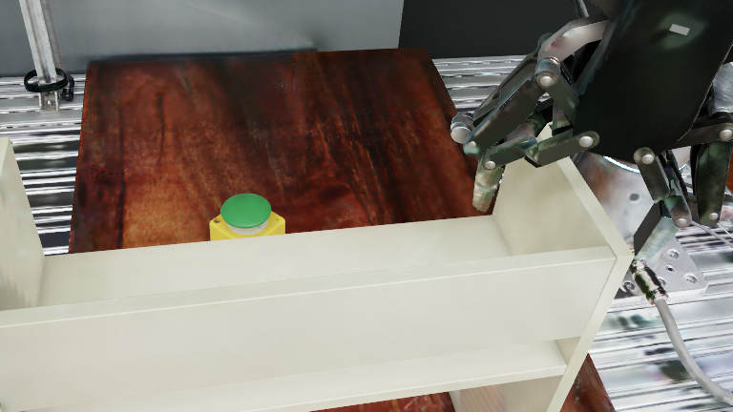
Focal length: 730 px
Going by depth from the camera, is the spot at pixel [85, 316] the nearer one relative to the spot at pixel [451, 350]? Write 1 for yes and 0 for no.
1
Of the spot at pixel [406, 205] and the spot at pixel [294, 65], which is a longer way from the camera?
spot at pixel [294, 65]
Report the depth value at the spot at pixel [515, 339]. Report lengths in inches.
19.8
